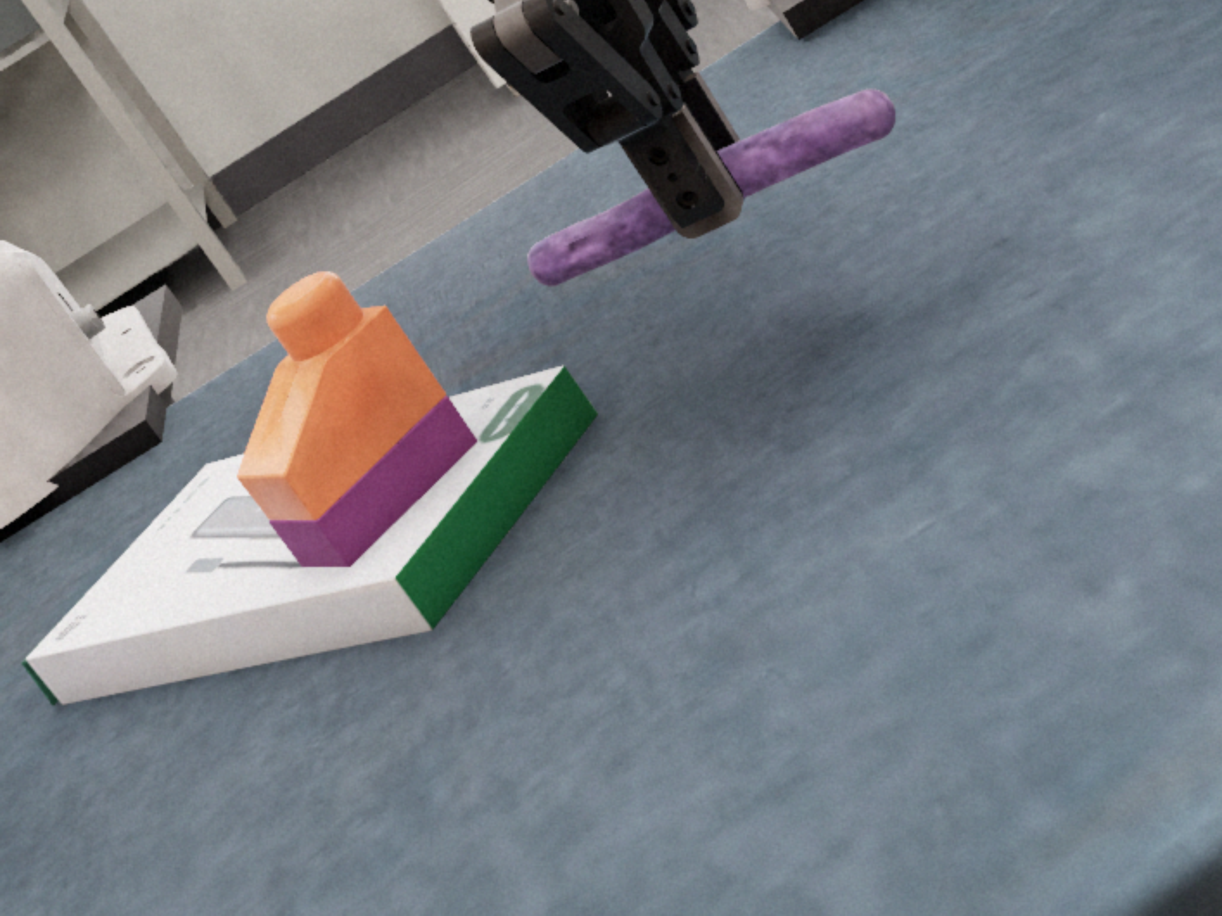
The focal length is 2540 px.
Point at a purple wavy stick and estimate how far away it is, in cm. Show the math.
Location: (773, 149)
Endpoints: (731, 173), (893, 104)
Apparent size = √((893 - 731)² + (173 - 104)²) = 176 px
Real size ≈ 5.4 cm
Distance = focal length · real size / apparent size = 2540 · 5.4 / 176 = 77.9 cm
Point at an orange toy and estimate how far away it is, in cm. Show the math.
Location: (310, 427)
Endpoints: (240, 464), (392, 316)
Apparent size = √((392 - 240)² + (464 - 316)²) = 212 px
Real size ≈ 6.8 cm
Distance = focal length · real size / apparent size = 2540 · 6.8 / 212 = 81.5 cm
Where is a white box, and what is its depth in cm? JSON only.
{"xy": [139, 635], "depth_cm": 85.7}
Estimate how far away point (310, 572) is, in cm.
82.3
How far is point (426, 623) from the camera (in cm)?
79.1
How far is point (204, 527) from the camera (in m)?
0.914
